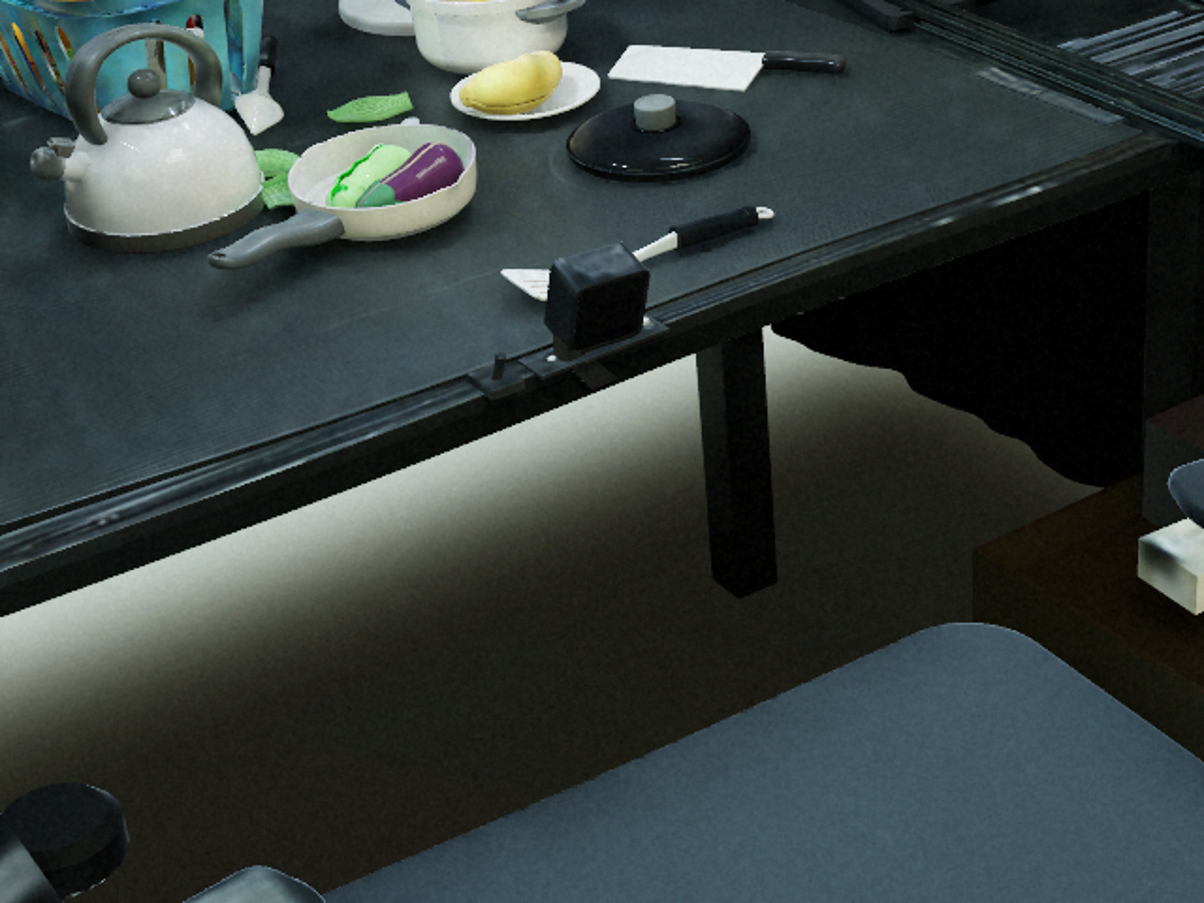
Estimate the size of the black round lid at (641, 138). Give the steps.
Real size: about 11.7 cm
Edge pixels: (568, 138), (750, 138)
Apparent size = 750 - 568 = 182 px
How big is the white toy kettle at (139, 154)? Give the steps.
Real size: about 13.5 cm
Edge pixels: (95, 37), (176, 250)
Apparent size = sqrt((176 - 95)^2 + (250 - 37)^2) = 228 px
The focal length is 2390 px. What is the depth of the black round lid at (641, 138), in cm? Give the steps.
Depth = focal length * real size / apparent size = 2390 * 11.7 / 182 = 153.6 cm
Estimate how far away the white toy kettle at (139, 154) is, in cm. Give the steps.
Depth = focal length * real size / apparent size = 2390 * 13.5 / 228 = 141.5 cm
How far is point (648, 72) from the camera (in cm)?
163.5
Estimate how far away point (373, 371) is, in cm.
129.7
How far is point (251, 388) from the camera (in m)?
1.292
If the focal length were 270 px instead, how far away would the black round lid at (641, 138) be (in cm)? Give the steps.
Depth = focal length * real size / apparent size = 270 * 11.7 / 182 = 17.4 cm
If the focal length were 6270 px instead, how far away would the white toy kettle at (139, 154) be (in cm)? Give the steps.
Depth = focal length * real size / apparent size = 6270 * 13.5 / 228 = 371.2 cm
